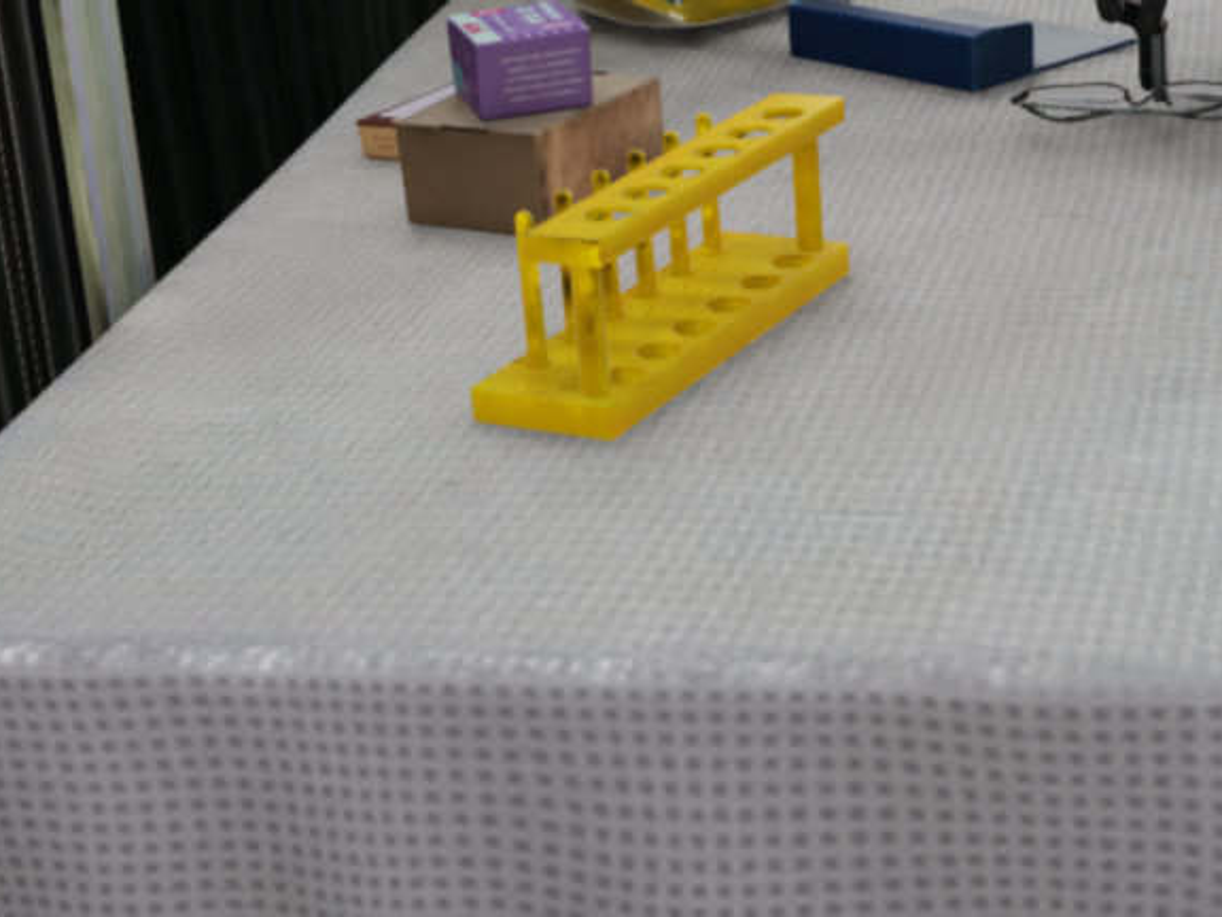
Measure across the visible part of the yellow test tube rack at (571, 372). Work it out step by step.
Physical span ≈ 9.0 cm
Edge pixels: (616, 180), (716, 366)
Apparent span = √((716 - 616)² + (366 - 180)²) = 211 px
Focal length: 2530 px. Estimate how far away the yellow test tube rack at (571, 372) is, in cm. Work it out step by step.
Depth = focal length · physical span / apparent span = 2530 · 9.0 / 211 = 107.9 cm
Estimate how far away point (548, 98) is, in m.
1.259
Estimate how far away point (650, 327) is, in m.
1.072
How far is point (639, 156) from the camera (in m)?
1.085
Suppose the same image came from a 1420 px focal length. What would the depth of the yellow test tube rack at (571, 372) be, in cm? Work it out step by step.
Depth = focal length · physical span / apparent span = 1420 · 9.0 / 211 = 60.6 cm
